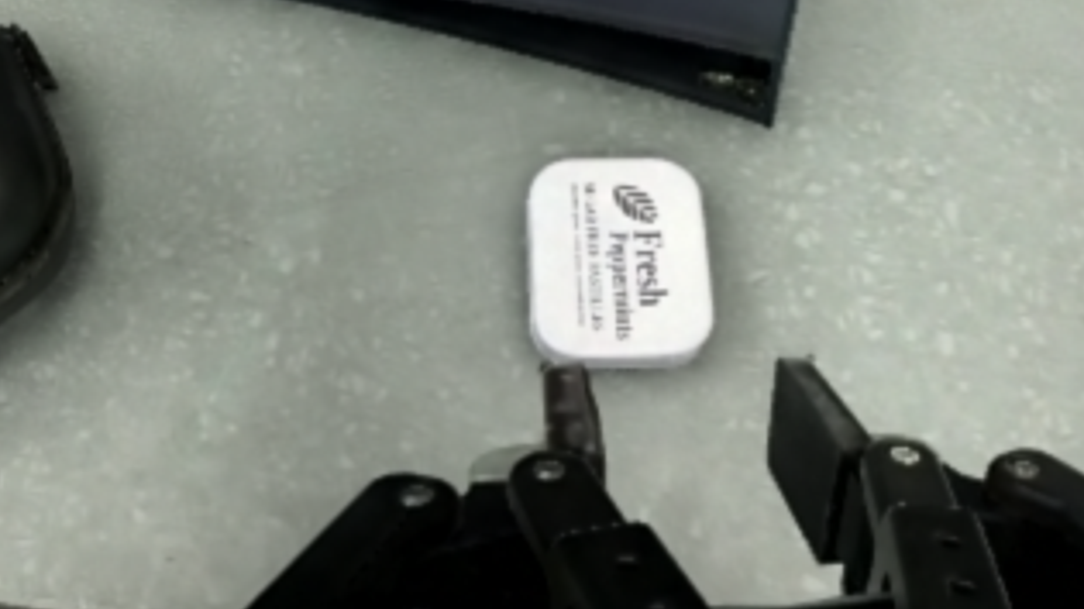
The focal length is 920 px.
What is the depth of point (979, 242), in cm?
26.3
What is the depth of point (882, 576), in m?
0.104
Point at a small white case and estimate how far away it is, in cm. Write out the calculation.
Position in the image: (607, 263)
Edges: (530, 263), (708, 263)
Span in the image = 708 − 530 = 178 px
Real span ≈ 4.9 cm
Depth = focal length × real span / span in the image = 920 × 4.9 / 178 = 25.3 cm
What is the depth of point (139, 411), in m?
0.249
